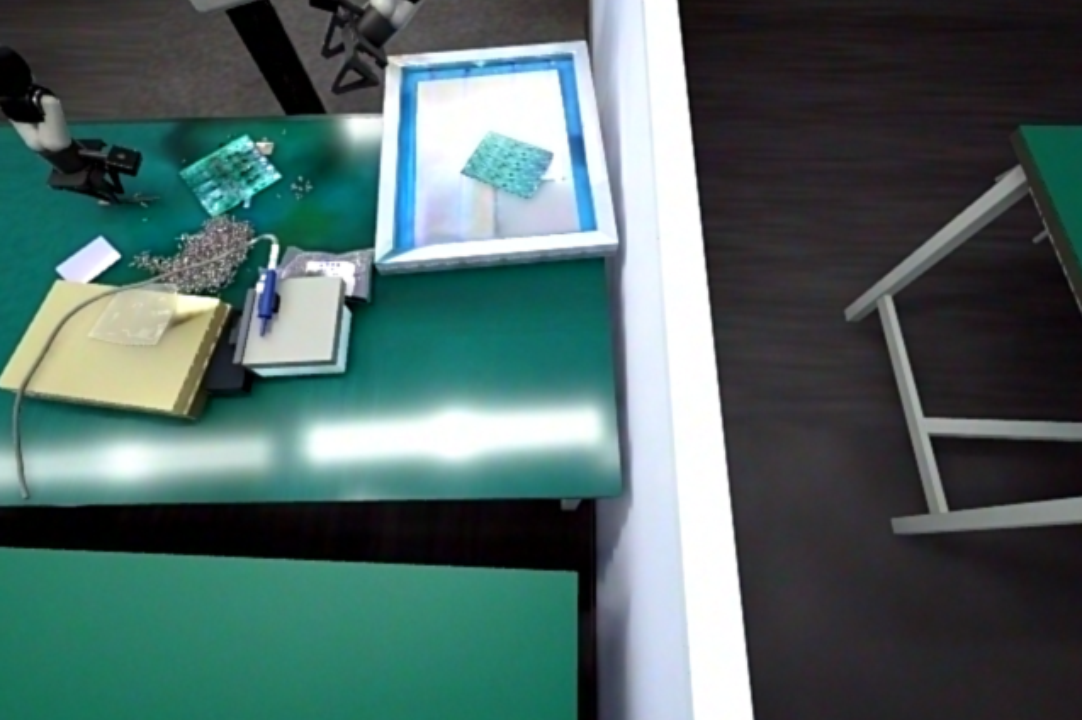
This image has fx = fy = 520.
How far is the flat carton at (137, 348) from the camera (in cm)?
82.8
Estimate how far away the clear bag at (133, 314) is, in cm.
82.8
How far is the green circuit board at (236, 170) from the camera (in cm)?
98.0
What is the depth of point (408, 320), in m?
0.89
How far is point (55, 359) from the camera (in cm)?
81.0
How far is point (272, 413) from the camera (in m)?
0.83
